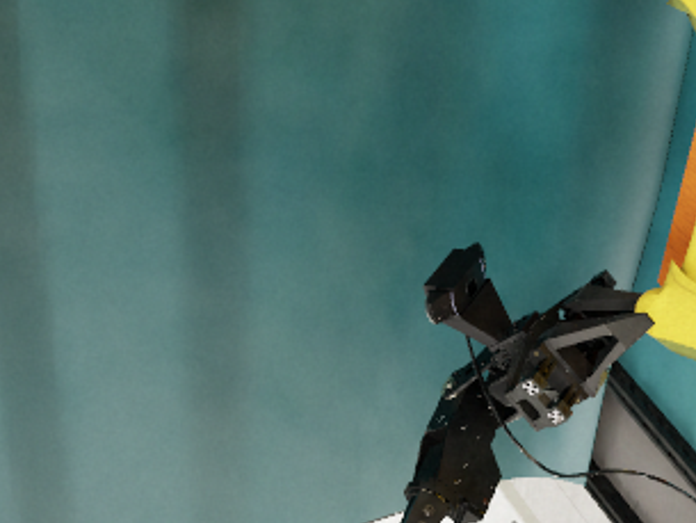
From where this photo was taken, how far away is pixel x=106, y=115? Give it in centimeters. 108
From where this photo was taken, how far away is pixel x=334, y=199? Give it in centimeters. 122
From where this photo was taken, how far away is pixel x=669, y=74? Give it in centimeters. 125
From where this photo was taken, how far away is pixel x=247, y=455? Give it in centimeters. 136
From where this photo was taken, how far away is pixel x=300, y=346? Give it in centimeters. 131
From where this photo was taken, how far away is pixel x=633, y=515? Give it in centimeters. 151
